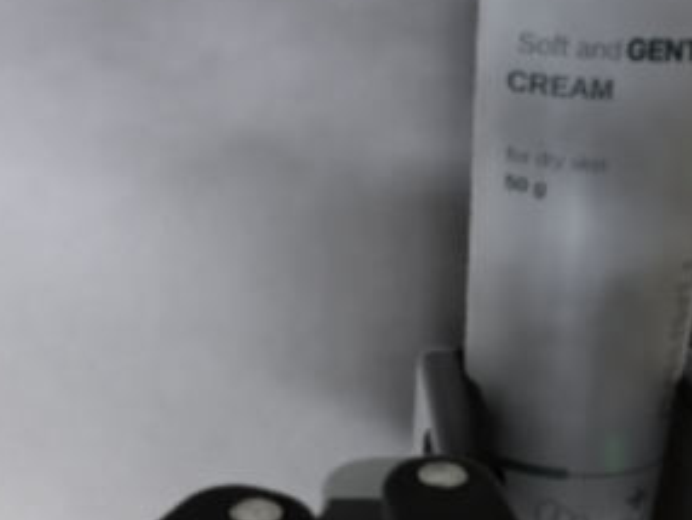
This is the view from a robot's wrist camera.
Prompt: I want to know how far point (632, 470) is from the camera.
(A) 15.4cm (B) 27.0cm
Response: A

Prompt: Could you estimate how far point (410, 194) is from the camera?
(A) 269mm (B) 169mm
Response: B

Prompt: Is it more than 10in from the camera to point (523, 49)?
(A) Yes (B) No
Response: B

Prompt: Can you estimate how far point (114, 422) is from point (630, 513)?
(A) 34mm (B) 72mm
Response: B

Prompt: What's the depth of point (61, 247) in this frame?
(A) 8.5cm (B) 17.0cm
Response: B

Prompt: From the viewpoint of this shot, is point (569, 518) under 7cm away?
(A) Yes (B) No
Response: B

